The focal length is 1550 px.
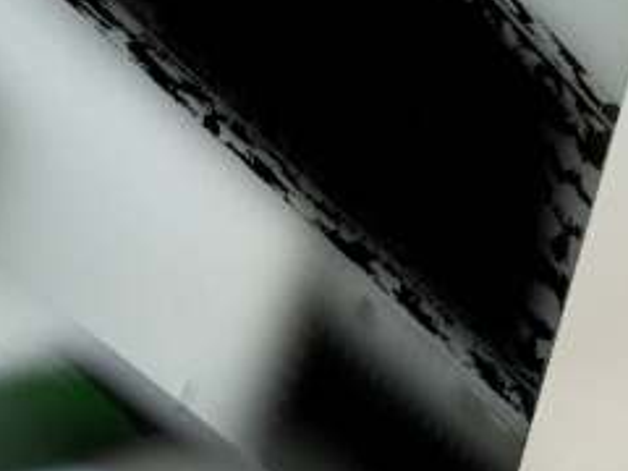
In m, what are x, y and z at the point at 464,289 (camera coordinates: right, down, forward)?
(0.331, 0.118, 3.412)

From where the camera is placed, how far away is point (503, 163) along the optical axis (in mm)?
3612

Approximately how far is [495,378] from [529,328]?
0.184 meters

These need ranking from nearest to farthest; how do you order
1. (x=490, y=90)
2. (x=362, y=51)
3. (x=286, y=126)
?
(x=286, y=126), (x=362, y=51), (x=490, y=90)

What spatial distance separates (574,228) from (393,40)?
688 mm

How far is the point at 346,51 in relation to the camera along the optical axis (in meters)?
3.319

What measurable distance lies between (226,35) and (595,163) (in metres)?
1.201

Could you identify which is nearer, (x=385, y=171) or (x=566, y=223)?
(x=385, y=171)

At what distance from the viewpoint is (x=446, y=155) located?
3.472m

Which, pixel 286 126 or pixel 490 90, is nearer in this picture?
pixel 286 126

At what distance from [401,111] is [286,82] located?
34.2 cm

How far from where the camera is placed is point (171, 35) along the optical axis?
2976 millimetres

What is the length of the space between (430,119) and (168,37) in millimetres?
740

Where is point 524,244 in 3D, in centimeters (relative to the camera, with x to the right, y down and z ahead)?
(48.8, 2.1, 359.8)

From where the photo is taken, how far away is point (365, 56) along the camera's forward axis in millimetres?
3357

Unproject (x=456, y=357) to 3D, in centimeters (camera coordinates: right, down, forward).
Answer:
(30.7, 26.2, 334.3)

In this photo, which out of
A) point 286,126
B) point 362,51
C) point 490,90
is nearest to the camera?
point 286,126

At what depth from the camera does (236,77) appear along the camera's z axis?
3.073 metres

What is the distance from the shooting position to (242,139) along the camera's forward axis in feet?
9.988

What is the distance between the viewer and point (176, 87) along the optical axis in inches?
116.35

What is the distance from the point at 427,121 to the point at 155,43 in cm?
76.3

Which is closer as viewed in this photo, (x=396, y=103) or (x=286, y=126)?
(x=286, y=126)

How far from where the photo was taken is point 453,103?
3.534 meters
